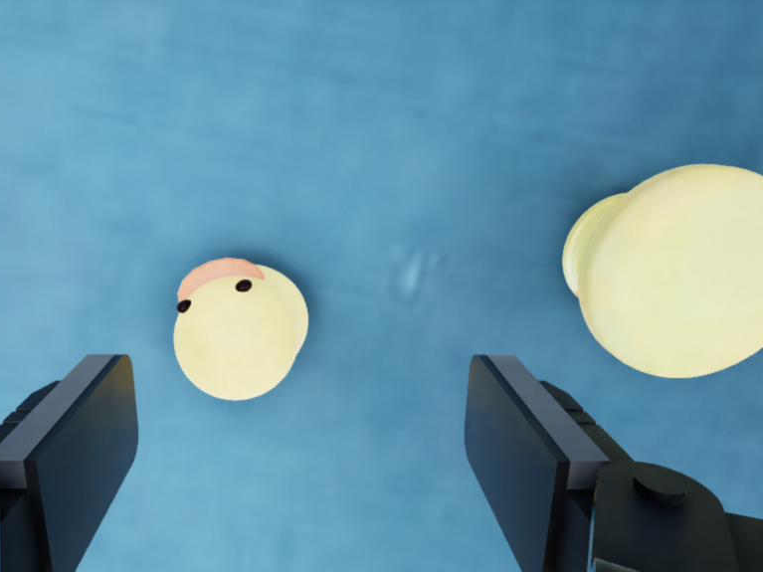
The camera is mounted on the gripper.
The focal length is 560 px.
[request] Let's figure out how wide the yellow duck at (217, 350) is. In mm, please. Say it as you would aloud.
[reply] Thirty-three millimetres
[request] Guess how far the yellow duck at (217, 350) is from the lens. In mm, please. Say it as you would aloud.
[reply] One hundred twenty-five millimetres
